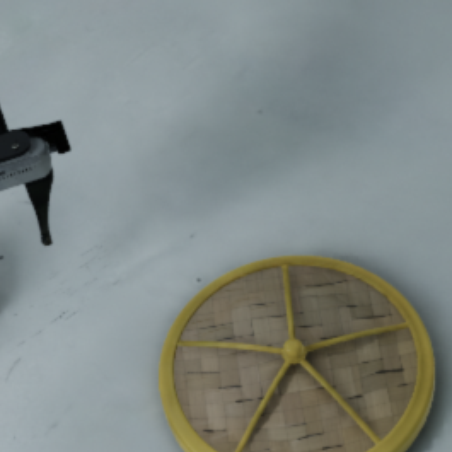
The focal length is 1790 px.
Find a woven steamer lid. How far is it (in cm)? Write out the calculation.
Position in the image: (348, 347)
Endpoints: (159, 377), (434, 377)
Size in pixels = 434 - 159 = 275 px
True size ≈ 22.1 cm
Depth = focal length × true size / size in pixels = 1790 × 22.1 / 275 = 143.9 cm
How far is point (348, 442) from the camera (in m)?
1.40
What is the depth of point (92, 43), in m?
1.67
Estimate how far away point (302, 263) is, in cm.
149.0
